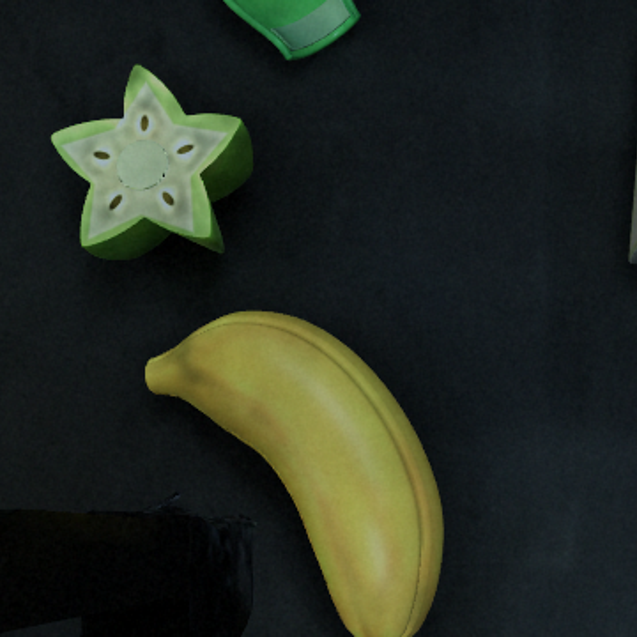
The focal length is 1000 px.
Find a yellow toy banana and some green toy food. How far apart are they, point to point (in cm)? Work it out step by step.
Yellow toy banana: pixel (303, 374), depth ≈ 22.7 cm
Green toy food: pixel (151, 147), depth ≈ 24.2 cm
Gap across the image ≈ 6.7 cm
Depth gap = 24.2 - 22.7 = 1.5 cm
Distance = sqrt(gap across the image^2 + depth gap^2) = sqrt(6.7^2 + 1.5^2) = 6.9 cm
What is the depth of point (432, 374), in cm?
26.1
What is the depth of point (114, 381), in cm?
25.8
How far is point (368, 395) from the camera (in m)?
0.231
